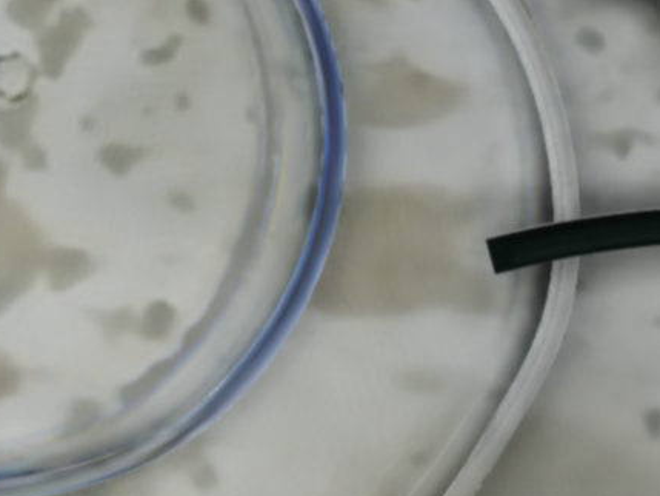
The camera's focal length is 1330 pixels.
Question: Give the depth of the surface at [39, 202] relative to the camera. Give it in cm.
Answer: 29.1

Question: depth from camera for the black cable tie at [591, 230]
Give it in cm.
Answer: 27.2

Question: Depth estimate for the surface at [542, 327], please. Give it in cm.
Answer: 27.8

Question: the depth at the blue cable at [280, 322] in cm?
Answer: 28.4

